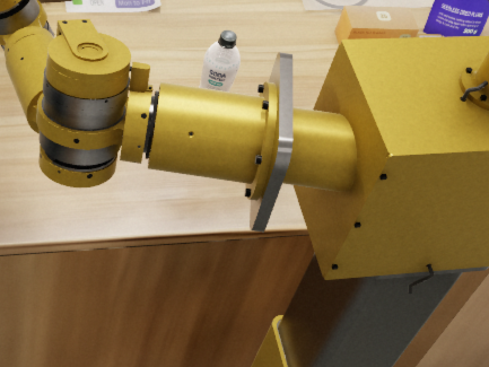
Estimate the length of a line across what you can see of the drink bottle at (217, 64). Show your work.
Actual size ≈ 6.5 cm
Endpoints: (203, 62), (238, 69)
Size in pixels = √((238 - 203)² + (69 - 62)²) = 36 px
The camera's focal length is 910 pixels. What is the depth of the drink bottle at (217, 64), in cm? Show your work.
Distance = focal length · actual size / size in pixels = 910 · 6.5 / 36 = 164.3 cm
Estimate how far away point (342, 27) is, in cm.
196.9
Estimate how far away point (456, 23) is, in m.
2.014
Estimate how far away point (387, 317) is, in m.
1.283
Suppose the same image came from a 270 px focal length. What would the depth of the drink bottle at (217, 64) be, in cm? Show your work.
Distance = focal length · actual size / size in pixels = 270 · 6.5 / 36 = 48.8 cm
